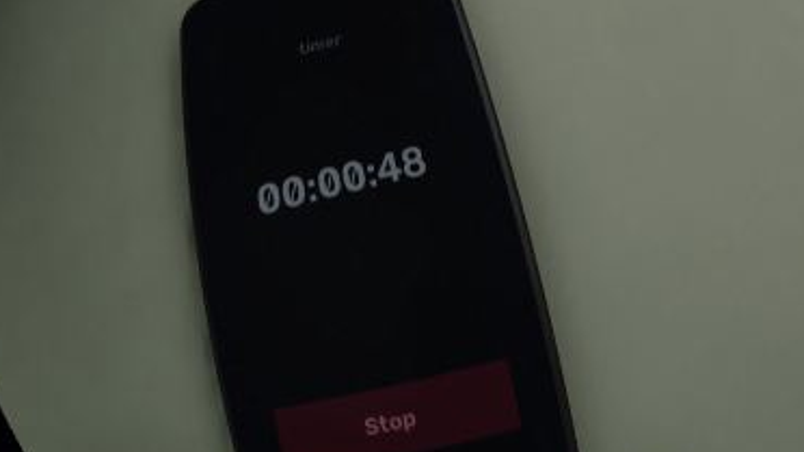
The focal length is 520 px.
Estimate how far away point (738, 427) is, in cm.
12.1
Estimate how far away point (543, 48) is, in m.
0.141
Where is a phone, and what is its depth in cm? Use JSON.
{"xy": [329, 96], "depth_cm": 13.0}
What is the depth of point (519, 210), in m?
0.124
